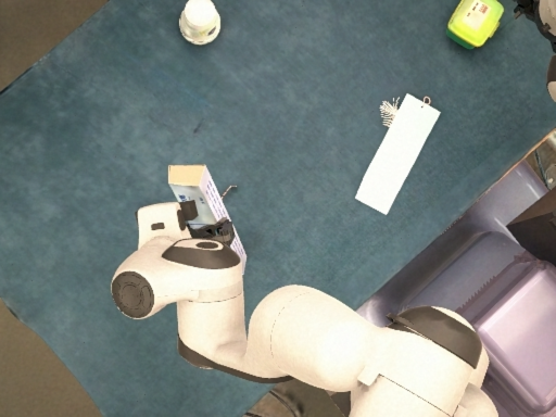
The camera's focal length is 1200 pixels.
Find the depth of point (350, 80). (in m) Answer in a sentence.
The camera is 2.15 metres from point (350, 80).
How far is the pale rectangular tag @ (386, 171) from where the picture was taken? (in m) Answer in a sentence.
The camera is 2.14 metres from the pale rectangular tag @ (386, 171).
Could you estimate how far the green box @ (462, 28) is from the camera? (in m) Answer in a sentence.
The depth is 2.10 metres.
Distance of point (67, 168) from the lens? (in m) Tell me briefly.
Approximately 2.10 metres.
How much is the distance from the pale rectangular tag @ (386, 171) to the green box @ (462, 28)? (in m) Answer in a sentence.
My estimate is 0.28 metres.
